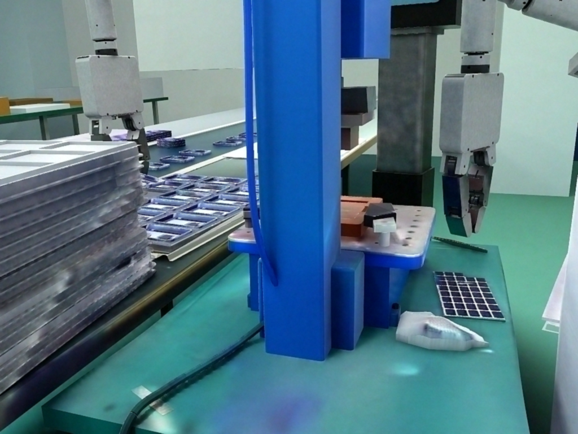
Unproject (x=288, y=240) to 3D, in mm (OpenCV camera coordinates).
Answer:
(0, 26, 601)

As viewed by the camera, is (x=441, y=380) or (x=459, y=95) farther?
(x=459, y=95)

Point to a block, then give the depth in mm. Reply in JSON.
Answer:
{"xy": [386, 220], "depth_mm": 704}

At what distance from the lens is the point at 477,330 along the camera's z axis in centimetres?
69.3

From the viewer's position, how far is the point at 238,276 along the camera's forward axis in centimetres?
89.1

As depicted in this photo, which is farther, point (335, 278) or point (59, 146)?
point (59, 146)

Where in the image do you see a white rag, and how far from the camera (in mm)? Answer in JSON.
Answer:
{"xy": [434, 328], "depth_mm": 653}

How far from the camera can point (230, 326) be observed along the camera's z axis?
0.721 metres

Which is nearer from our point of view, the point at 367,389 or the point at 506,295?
the point at 367,389

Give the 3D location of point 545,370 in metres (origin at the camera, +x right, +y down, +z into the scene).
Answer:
(0.921, 0.550, 1.927)

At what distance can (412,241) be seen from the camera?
2.343ft

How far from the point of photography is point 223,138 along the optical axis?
234.3 cm

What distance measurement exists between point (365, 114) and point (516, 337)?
176.4cm

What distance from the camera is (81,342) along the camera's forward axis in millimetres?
610

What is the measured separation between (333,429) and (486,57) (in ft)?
2.172

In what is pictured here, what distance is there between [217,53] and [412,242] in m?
0.346

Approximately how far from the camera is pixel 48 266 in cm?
60.0

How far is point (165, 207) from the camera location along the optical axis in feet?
3.629

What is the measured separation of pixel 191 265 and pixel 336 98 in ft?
1.227
